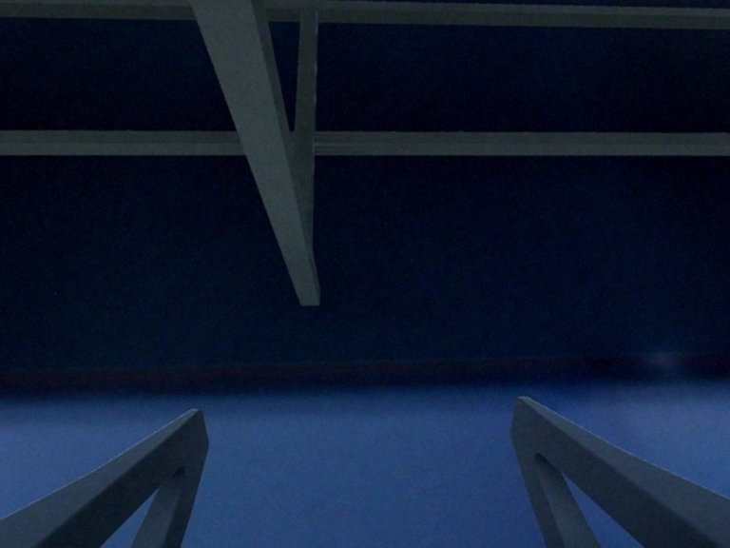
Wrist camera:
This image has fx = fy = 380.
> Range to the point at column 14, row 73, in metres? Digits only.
1.034
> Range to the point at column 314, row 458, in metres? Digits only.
0.690
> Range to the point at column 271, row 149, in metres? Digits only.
0.368
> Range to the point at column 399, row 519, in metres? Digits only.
0.658
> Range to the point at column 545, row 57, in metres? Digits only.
1.144
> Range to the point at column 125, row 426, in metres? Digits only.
0.699
